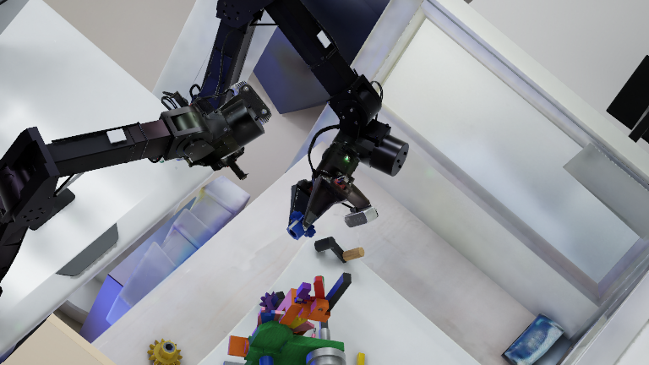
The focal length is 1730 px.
(1) Between pixel [471, 320] and the orange bracket at [328, 305], what's closest to the camera?
Solution: The orange bracket at [328, 305]
(2) How far does pixel [224, 313] lie from the point of view of this shot?
Solution: Approximately 290 centimetres
(3) How far is the crank at [324, 242] from where the picture was taken?
Solution: Approximately 295 centimetres
(4) Could you tell me how far apart pixel [471, 320] and the red lever at [318, 279] really are?
Solution: Approximately 62 centimetres
(5) More than 200 centimetres between the camera and the red lever at [318, 279]? Yes or no?
Solution: Yes
(6) Is the yellow gear at [164, 351] at less than 100 centimetres from the camera? Yes or no?
Solution: No
